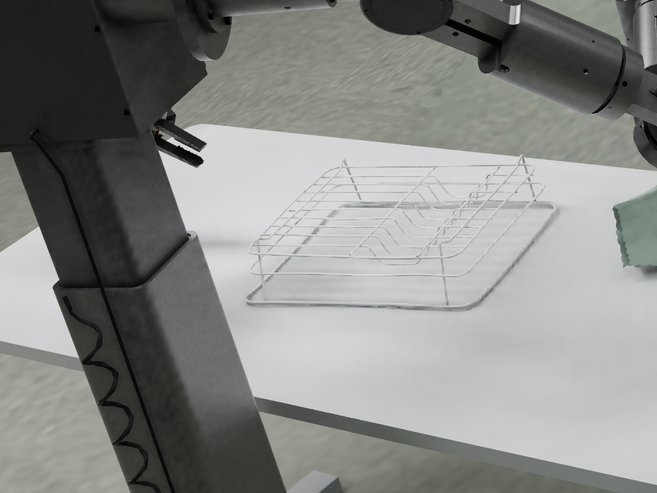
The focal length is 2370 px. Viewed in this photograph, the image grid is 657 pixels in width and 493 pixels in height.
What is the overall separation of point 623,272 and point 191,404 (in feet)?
2.150

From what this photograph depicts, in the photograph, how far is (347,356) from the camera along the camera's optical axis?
3.303 m

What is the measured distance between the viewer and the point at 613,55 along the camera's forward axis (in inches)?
107.28

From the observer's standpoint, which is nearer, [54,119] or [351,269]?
[54,119]

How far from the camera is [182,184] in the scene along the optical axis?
4.026 m

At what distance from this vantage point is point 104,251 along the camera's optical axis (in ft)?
9.753

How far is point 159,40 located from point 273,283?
0.791 m

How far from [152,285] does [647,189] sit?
34.53 inches

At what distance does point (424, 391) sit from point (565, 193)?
21.59 inches

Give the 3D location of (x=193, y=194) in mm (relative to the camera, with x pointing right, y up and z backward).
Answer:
(-226, 87, -3973)

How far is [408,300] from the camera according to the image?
3402 millimetres

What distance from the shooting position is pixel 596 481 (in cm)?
286.8

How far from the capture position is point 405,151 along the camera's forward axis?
3882mm

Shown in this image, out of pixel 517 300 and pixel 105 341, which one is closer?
pixel 105 341

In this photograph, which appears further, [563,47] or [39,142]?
[39,142]

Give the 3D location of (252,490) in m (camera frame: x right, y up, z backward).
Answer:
(-0.102, -0.326, -3.164)

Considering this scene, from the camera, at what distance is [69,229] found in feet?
9.782
